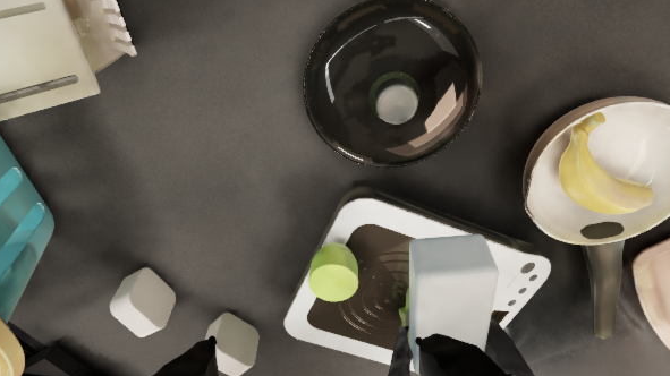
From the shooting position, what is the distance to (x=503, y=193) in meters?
0.347

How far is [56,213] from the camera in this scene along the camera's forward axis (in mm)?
358

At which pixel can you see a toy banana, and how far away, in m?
[598,188], 0.307 m

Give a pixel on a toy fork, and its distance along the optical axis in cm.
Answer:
(94, 26), 21.3 cm

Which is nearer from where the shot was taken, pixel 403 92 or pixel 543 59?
pixel 403 92

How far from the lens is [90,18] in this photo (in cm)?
21.1

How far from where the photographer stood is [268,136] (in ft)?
1.059

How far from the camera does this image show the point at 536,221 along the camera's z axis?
1.053 ft

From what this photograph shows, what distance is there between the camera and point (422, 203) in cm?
35.2

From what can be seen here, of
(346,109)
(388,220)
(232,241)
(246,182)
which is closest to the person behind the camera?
(346,109)

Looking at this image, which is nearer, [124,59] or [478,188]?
[124,59]

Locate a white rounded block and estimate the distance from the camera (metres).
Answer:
(135, 305), 0.351 metres

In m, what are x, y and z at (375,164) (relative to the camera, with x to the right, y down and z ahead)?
(0.028, -0.016, 0.318)

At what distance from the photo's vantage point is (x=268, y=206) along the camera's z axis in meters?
0.354

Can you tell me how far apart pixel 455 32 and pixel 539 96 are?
0.268ft

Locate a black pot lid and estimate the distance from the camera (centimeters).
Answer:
(399, 88), 26.9 centimeters

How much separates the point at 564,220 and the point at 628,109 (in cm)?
9.0

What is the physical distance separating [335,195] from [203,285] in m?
0.147

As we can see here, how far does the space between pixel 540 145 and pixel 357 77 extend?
5.01 inches

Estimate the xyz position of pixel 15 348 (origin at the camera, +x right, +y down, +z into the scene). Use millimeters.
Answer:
(-181, 91, 259)

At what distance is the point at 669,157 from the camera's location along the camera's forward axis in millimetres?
319
